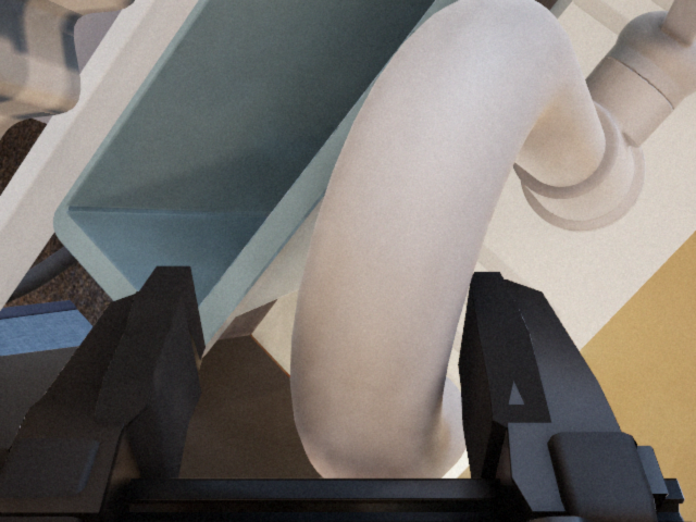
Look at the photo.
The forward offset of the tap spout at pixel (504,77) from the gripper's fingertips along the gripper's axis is 1.1 cm.
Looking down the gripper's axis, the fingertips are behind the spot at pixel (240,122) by 10.1 cm.
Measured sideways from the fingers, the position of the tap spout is 2.8 cm right.
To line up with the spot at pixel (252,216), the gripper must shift left.
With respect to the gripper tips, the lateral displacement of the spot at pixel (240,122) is 2.9 cm left.
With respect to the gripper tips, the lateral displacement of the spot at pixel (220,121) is 3.3 cm left.
